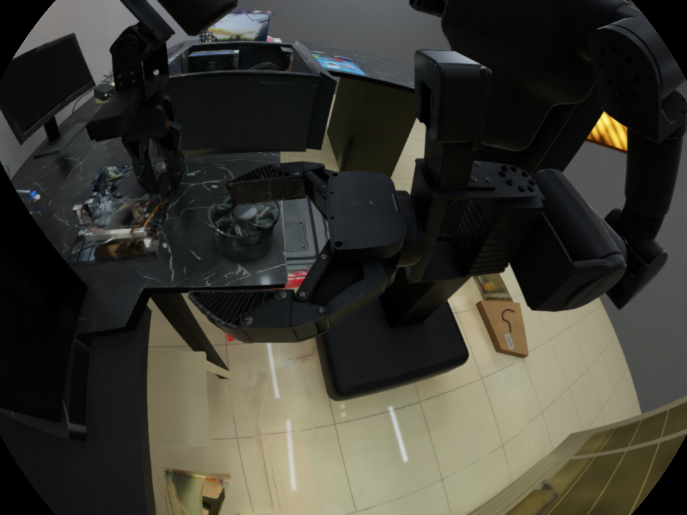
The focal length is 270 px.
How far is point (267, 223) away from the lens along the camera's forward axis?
14.16 inches

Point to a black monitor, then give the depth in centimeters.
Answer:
(68,136), 42.4 centimeters

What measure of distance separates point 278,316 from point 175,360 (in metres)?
0.631

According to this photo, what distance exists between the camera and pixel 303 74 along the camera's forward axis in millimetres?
408

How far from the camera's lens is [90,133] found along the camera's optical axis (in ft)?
0.536

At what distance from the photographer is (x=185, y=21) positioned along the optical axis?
17.5 centimetres

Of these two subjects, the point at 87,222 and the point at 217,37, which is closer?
the point at 87,222

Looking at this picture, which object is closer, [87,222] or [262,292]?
[262,292]

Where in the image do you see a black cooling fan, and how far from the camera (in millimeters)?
(251, 226), 340 millimeters

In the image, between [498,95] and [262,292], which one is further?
[498,95]

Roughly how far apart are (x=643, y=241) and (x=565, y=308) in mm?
257

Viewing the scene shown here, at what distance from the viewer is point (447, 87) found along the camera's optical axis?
0.091m

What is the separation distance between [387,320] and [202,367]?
66.7 cm

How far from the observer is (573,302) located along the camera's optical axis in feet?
0.537

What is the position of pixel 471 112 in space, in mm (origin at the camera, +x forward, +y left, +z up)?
(100, -59, 66)

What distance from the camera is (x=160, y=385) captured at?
1.676 ft

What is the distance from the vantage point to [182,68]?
51.9 cm

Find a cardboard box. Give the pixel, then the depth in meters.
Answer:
(516, 344), 1.309 meters

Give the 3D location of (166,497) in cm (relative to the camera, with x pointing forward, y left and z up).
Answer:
(38.1, 46.7, -63.6)

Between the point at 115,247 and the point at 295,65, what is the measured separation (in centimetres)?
64.2
